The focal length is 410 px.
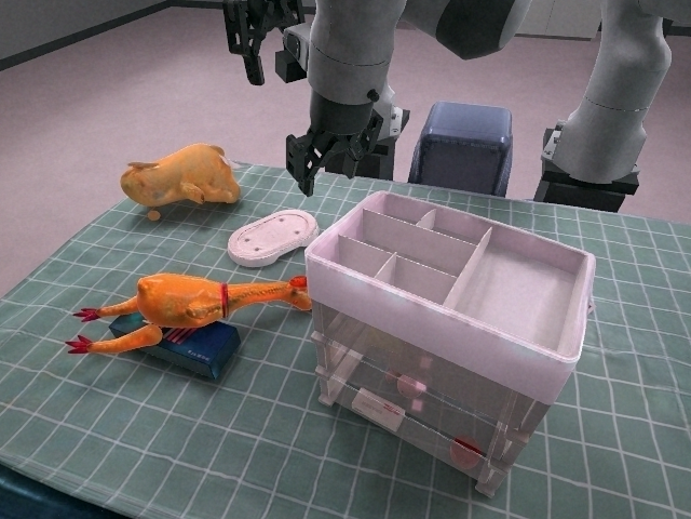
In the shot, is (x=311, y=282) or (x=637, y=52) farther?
(x=637, y=52)

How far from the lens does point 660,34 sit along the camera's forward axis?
2.299 feet

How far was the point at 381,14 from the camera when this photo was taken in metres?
0.370

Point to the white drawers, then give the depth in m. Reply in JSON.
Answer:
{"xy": [405, 308], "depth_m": 0.311}

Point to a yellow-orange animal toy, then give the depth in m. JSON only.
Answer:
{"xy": [147, 182], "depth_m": 0.723}

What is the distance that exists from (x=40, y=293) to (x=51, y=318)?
7.4cm

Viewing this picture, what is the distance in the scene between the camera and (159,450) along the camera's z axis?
463 mm

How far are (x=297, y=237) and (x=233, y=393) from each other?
288 millimetres

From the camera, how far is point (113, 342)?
0.516 meters

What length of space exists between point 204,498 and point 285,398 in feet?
0.434

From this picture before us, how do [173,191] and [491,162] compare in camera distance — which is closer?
[173,191]

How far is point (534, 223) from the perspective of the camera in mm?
748

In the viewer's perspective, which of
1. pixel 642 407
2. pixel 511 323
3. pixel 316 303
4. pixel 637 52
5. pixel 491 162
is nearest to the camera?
pixel 511 323

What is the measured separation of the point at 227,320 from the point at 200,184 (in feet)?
0.917

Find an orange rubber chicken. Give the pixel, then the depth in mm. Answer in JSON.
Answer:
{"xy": [153, 294], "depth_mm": 506}

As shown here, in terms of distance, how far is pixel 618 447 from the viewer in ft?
1.495

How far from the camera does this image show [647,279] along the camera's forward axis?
641 millimetres

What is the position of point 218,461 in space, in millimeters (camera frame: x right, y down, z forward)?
(-139, 220, 452)

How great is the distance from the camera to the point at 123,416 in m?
0.493

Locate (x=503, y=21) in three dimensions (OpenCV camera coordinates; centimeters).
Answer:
(14.5, -21.9, 37.9)
